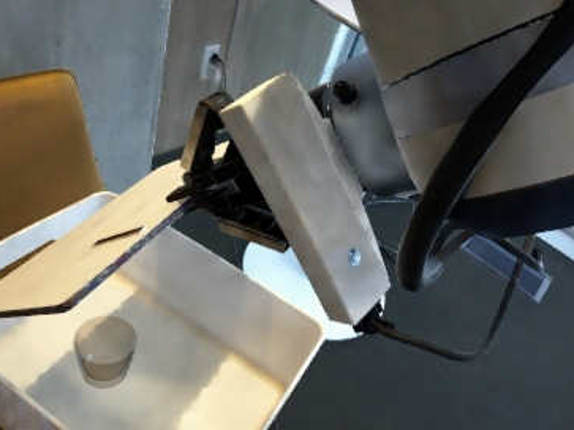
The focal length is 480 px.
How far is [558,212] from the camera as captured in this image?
15.8cm

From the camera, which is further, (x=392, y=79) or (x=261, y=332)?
(x=261, y=332)

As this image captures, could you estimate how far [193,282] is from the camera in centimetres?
67.7

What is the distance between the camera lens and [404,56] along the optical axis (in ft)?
0.54

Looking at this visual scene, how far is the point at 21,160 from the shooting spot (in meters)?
0.64

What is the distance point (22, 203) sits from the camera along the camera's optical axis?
67.1cm

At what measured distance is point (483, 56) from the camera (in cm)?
14.5

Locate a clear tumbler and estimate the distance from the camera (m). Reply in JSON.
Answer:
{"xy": [108, 345], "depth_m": 0.631}

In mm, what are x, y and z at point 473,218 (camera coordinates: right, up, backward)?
(66, -2, -172)

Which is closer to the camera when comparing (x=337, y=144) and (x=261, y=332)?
(x=337, y=144)

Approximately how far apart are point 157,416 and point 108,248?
33.9cm

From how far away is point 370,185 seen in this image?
11.24 inches

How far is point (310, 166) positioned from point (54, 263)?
26.9cm

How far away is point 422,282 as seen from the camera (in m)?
0.21

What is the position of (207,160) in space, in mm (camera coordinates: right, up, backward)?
(-63, 42, -376)

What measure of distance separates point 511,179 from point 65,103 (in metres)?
0.66

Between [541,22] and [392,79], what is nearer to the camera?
[541,22]

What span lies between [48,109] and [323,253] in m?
0.56

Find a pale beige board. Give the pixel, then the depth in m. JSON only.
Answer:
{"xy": [46, 285], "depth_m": 0.340}
